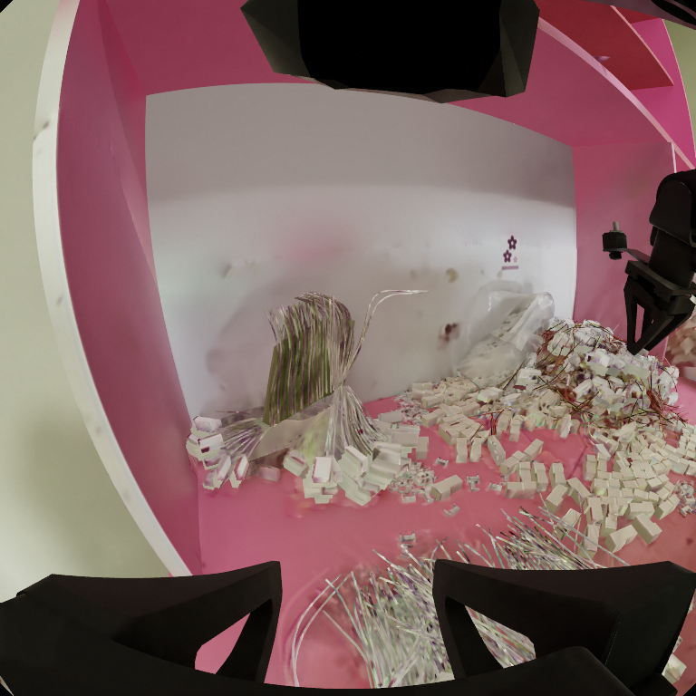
(1) Verify: the spot at (208,480) has smaller depth from the camera than the spot at (594,609). Answer in JSON.
Solution: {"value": false}
(2) Can you tell how far the spot at (479,488) is from the camera? Measure in centimetres. Answer in JSON.
Solution: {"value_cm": 23.9}
(3) Is the spot at (446,394) more distant from the camera than 80 cm? Answer in JSON.
Solution: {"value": false}
(4) Estimate, in the real 3D scene, the distance from the spot at (594,609) to the spot at (518,425). Measure in centimetres. Answer in JSON.
Solution: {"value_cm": 31.4}
(5) Which of the spot at (518,425) and the spot at (458,578) is at the front, depth-wise? Answer in JSON.
Solution: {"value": "spot at (458,578)"}
(6) What's the distance to the spot at (294,350) from the camera position? Measure in centimetres. Answer in JSON.
Solution: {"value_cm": 23.2}
(7) What distance separates the spot at (446,394) from the spot at (458,578)? Measure in centimetres. Answer in JSON.
Solution: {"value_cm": 32.5}
